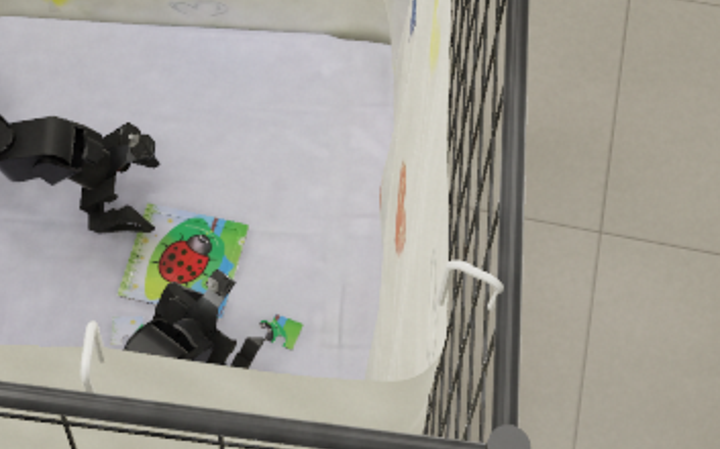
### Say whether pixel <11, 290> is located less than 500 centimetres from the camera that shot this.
Yes.

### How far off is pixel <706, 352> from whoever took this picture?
From where the picture was taken, pixel <706, 352> is about 289 centimetres away.

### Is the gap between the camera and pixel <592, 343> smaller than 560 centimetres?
Yes.

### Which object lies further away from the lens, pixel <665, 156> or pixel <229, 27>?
Of the pair pixel <665, 156> and pixel <229, 27>, the one farther out is pixel <665, 156>.

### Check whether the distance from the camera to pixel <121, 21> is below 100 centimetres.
No.

